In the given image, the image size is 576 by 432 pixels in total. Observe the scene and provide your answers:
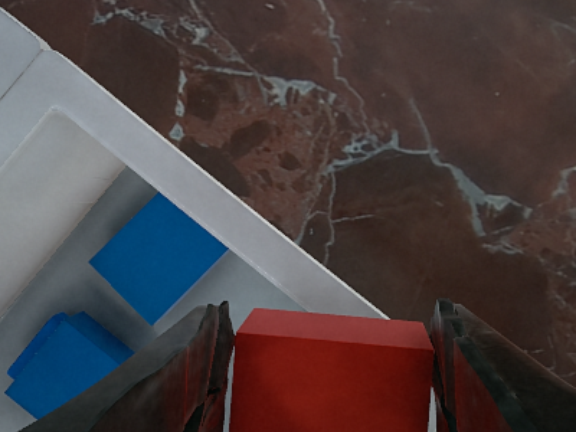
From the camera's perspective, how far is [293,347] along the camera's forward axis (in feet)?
0.293

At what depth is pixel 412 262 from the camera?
0.693 feet

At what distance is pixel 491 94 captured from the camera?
0.208 m

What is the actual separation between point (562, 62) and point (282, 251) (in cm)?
15.0

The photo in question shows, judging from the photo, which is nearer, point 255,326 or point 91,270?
point 255,326

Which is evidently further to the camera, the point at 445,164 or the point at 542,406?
the point at 445,164

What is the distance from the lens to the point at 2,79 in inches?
5.40

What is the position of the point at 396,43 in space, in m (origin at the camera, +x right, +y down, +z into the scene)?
(0.044, -0.069, 0.210)

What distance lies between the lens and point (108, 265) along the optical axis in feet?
0.647

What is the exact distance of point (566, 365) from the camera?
209 mm

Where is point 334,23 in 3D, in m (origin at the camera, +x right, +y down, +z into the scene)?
(0.019, -0.077, 0.211)

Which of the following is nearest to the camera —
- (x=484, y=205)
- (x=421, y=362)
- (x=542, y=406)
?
(x=542, y=406)

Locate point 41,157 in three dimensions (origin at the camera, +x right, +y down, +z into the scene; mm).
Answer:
(-66, -16, 150)

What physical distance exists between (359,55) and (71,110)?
0.384 feet

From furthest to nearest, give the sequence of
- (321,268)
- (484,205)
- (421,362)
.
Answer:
(484,205) > (321,268) > (421,362)

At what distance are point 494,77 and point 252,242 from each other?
0.436 feet

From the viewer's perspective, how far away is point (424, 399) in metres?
0.087

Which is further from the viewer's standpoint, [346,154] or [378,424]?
[346,154]

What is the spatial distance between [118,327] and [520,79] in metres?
0.183

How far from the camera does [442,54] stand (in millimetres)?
209

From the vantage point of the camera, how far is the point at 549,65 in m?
0.207

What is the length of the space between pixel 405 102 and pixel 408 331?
0.135 m

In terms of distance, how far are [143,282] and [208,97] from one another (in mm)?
75
